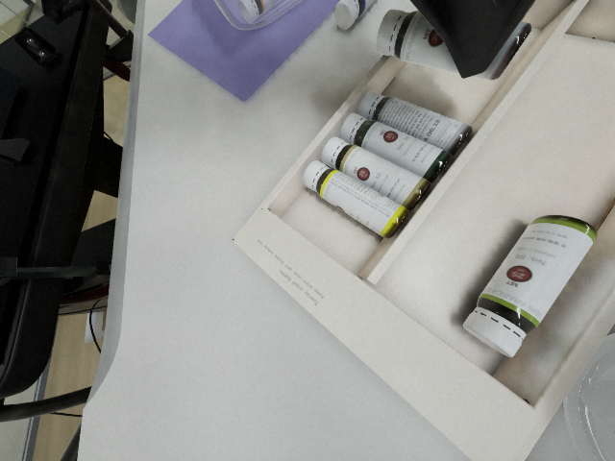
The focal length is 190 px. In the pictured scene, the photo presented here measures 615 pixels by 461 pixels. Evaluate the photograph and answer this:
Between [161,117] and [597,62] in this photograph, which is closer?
[597,62]

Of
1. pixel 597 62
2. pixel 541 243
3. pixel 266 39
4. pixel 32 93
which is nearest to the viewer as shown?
pixel 541 243

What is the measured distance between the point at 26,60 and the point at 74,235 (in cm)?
36.6

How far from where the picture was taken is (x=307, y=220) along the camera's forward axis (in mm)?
160

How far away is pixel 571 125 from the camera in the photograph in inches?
5.16

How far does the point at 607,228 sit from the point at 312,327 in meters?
0.182

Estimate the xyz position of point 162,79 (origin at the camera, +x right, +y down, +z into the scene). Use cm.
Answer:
(-20.0, -20.9, 26.8)

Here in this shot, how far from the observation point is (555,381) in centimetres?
8.5

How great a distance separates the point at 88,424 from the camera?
6.44 inches

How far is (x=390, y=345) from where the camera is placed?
102 millimetres

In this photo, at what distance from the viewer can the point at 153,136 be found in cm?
24.1

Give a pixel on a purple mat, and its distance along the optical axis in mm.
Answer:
(209, 40), 259 mm

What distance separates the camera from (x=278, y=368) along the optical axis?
0.139 m

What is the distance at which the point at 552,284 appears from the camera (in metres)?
0.094

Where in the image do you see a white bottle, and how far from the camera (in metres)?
(529, 287), 0.096 metres

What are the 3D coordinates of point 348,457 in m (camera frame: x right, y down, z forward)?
(0.025, 0.137, 0.117)

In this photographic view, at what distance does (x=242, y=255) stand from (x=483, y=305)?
166 millimetres

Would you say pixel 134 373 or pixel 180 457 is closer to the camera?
pixel 180 457

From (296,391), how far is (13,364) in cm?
26.4
